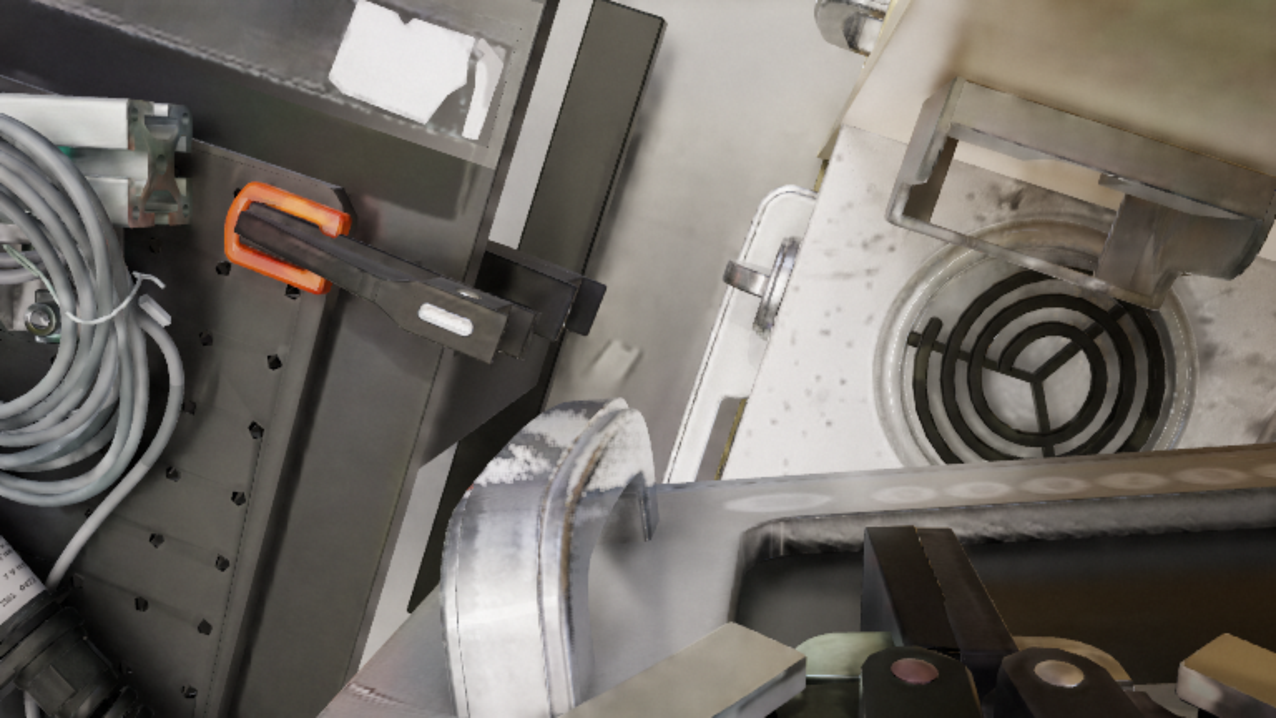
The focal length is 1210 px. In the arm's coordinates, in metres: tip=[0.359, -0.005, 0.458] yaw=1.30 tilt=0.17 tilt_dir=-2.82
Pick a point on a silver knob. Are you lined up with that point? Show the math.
Silver knob: at (743, 275)
Spot straight below the gripper: (833, 309)
Offset right in the picture ≈ -0.042 m
Offset up in the picture ≈ 0.012 m
Picture right, in the arm's axes = (cos(yaw), sin(yaw)) = (cos(1.30), sin(1.30)) = (0.267, 0.964)
Picture up, in the arm's axes = (-sin(yaw), cos(yaw)) = (-0.964, 0.267)
Move = offset right × picture right + offset up × picture up = -0.042 × (0.267, 0.964) + 0.012 × (-0.964, 0.267) = (-0.023, -0.037) m
New position = tip + move = (0.359, -0.005) + (-0.023, -0.037) = (0.336, -0.042) m
Length of the move = √((-0.023)² + (-0.037)²) = 0.044 m
Lined up (within 0.02 m)? 0.044 ≥ 0.02, so no
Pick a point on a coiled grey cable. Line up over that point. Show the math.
Coiled grey cable: at (87, 233)
Spot straight below the gripper: (833, 309)
Offset right in the picture ≈ -0.225 m
Offset up in the picture ≈ 0.040 m
Picture right, in the arm's axes = (cos(yaw), sin(yaw)) = (cos(1.30), sin(1.30)) = (0.267, 0.964)
Picture up, in the arm's axes = (-sin(yaw), cos(yaw)) = (-0.964, 0.267)
Move = offset right × picture right + offset up × picture up = -0.225 × (0.267, 0.964) + 0.040 × (-0.964, 0.267) = (-0.099, -0.206) m
New position = tip + move = (0.359, -0.005) + (-0.099, -0.206) = (0.260, -0.211) m
Length of the move = √((-0.099)² + (-0.206)²) = 0.229 m
Lined up before moving (within 0.02 m)? 0.229 ≥ 0.02, so no
